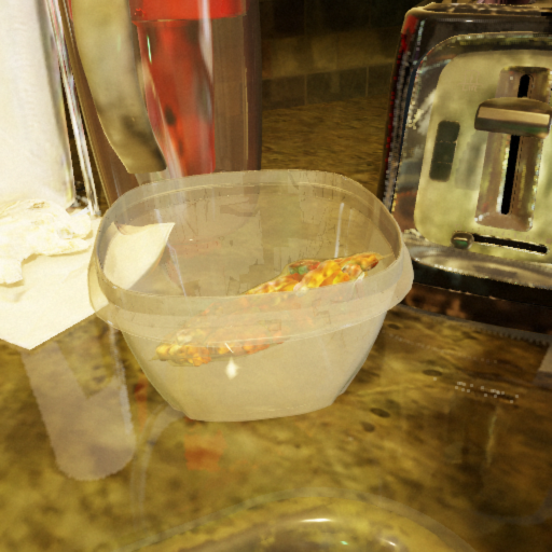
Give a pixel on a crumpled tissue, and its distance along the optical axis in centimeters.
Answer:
(22, 231), 49.8 centimeters

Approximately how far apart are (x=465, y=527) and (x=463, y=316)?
6.28 inches

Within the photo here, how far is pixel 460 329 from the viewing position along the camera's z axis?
40.0 centimetres

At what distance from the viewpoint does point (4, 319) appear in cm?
42.1

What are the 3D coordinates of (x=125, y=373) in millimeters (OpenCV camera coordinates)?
(-87, 57, 369)

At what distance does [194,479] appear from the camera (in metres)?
0.298

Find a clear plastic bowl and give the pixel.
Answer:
(188, 249)

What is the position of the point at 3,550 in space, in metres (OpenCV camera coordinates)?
(-0.114, 0.115, 0.266)

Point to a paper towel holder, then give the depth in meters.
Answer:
(86, 176), 0.537 meters

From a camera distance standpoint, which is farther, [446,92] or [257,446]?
[446,92]

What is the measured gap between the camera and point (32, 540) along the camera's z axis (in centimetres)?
27.0

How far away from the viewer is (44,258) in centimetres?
49.8

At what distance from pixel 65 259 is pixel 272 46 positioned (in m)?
0.478

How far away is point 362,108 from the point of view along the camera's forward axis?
87.5 cm

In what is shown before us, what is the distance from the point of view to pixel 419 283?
15.91 inches

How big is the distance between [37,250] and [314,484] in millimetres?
308

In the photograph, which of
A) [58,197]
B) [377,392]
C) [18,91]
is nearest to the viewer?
[377,392]

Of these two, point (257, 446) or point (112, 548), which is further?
point (257, 446)

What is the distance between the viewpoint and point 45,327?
411 mm

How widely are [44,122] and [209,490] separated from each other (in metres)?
0.352
